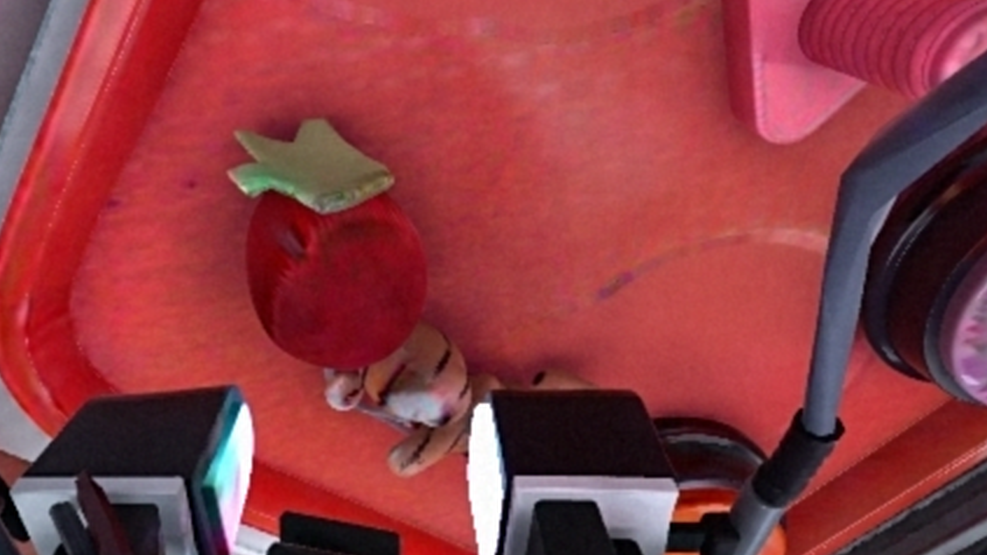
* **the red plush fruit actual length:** 6.0 cm
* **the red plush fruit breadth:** 4.0 cm
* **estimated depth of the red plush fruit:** 14.2 cm
